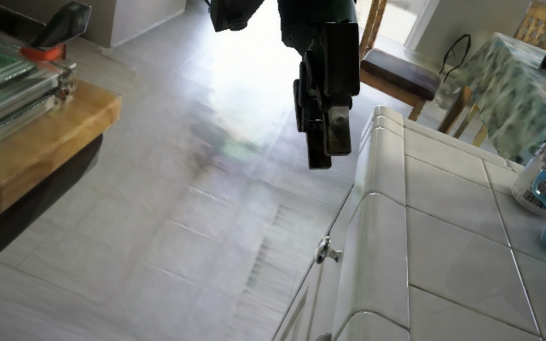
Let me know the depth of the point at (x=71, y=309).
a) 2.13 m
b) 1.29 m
b
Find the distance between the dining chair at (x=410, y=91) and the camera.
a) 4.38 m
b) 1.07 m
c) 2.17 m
c
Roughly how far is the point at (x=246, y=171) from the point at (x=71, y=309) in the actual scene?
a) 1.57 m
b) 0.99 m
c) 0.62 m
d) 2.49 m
b
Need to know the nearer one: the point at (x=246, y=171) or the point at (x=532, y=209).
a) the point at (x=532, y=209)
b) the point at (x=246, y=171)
a
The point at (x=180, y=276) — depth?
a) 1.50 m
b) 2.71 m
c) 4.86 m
a
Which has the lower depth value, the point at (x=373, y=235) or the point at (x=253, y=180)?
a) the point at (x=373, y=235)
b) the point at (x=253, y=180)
a
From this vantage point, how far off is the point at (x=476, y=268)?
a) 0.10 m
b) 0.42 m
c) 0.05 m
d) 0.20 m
b
